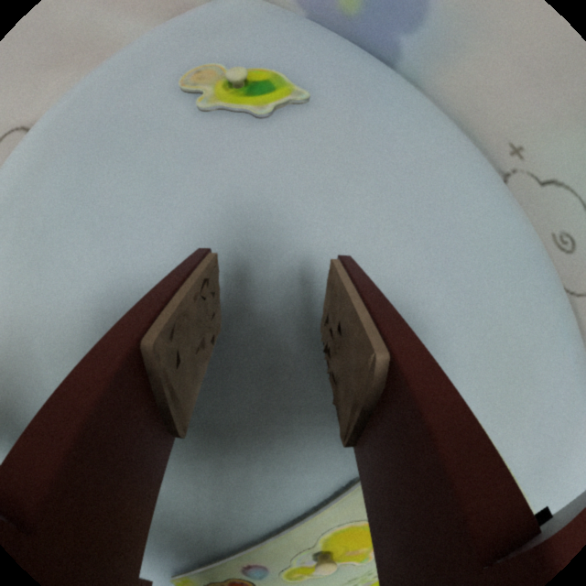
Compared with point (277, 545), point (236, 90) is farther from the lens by 20 mm.
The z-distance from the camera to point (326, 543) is 97 mm.
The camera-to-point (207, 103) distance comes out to 115 mm.
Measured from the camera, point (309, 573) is 94 mm away.
